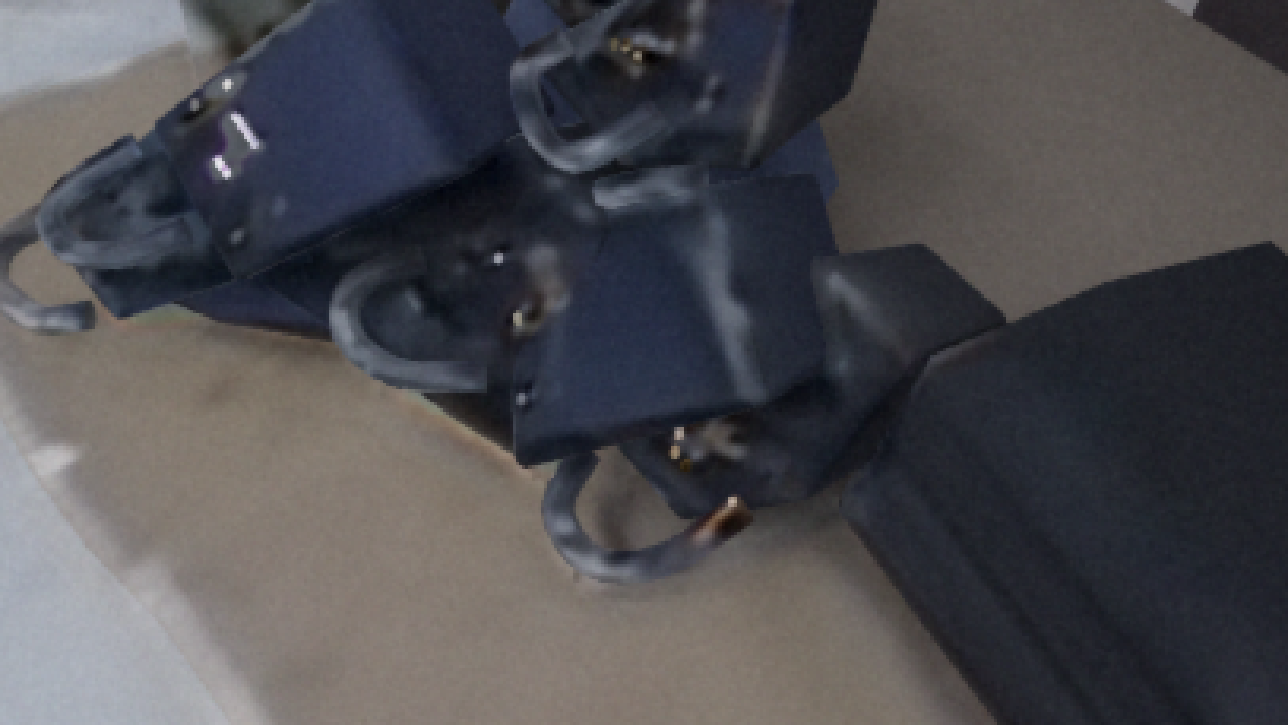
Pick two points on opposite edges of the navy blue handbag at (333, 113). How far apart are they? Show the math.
True span: about 24.5 cm
Edges: (187, 192), (502, 22)
Apparent span = sqrt((502 - 187)^2 + (192 - 22)^2) = 358 px
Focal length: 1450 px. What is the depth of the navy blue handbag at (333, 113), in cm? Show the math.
Distance from the camera = focal length * true span / apparent span = 1450 * 24.5 / 358 = 99.2 cm
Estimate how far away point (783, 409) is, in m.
0.895
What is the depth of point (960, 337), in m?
0.909
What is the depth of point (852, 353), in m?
0.892
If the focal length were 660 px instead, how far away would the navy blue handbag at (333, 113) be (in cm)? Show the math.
Distance from the camera = focal length * true span / apparent span = 660 * 24.5 / 358 = 45.2 cm
